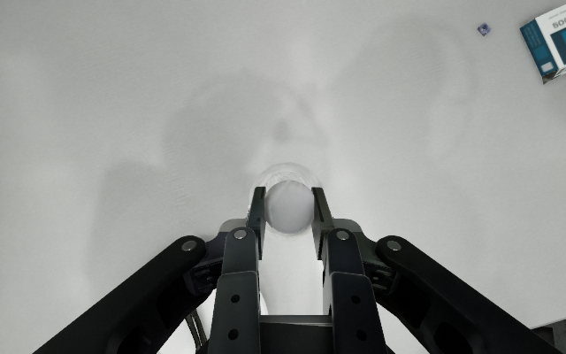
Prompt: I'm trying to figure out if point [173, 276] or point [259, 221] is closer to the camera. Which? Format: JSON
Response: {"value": "point [173, 276]"}

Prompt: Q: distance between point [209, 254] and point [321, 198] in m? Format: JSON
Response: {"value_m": 0.061}

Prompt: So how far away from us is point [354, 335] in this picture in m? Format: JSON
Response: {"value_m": 0.052}

